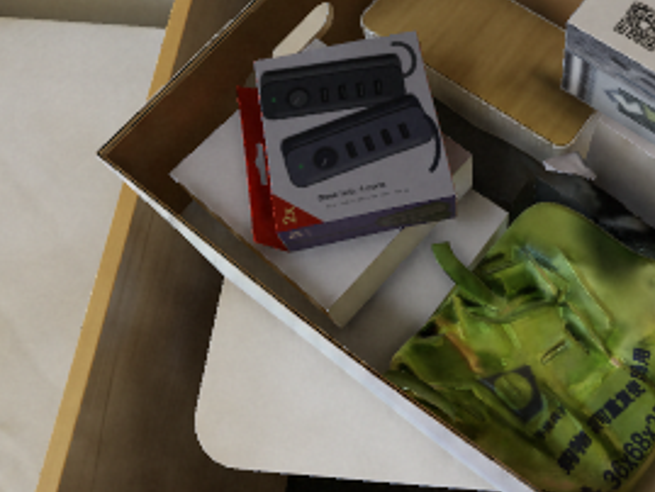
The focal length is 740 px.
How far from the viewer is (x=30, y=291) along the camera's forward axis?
1091mm

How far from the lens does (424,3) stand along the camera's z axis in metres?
0.598

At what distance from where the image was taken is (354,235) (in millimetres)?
490

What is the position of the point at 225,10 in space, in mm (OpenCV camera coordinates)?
(-109, -269, 878)

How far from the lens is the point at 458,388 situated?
455 mm

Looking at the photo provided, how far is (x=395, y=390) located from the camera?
1.358ft

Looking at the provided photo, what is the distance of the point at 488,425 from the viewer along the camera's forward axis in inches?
17.85

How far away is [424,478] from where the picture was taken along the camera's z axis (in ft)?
2.125

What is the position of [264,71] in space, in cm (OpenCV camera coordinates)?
(-3.8, -11.6, 50.5)

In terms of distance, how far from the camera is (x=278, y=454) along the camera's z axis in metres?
0.681
